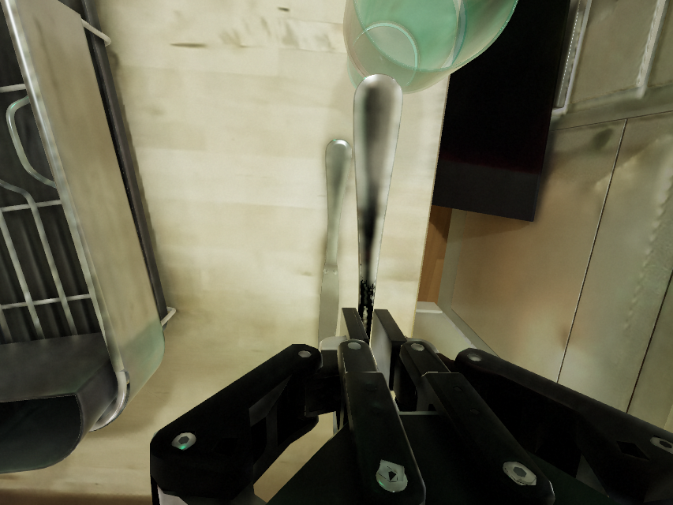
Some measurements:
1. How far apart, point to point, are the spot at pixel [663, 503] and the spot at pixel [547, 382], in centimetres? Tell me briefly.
3.3 centimetres
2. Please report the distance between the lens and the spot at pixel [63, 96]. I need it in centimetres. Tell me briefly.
Its depth is about 20.7 centimetres.
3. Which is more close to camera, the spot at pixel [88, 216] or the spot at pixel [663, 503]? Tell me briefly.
Closer: the spot at pixel [663, 503]
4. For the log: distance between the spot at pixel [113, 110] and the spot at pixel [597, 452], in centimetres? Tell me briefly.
35.8 centimetres
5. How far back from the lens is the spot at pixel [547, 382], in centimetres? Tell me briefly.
That's 10.8 centimetres.
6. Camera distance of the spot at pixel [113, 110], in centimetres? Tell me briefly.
27.5 centimetres, roughly.
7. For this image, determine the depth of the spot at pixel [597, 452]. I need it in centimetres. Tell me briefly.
8.6 centimetres or so.
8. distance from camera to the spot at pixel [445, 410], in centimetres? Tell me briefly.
It's about 8.8 centimetres away.
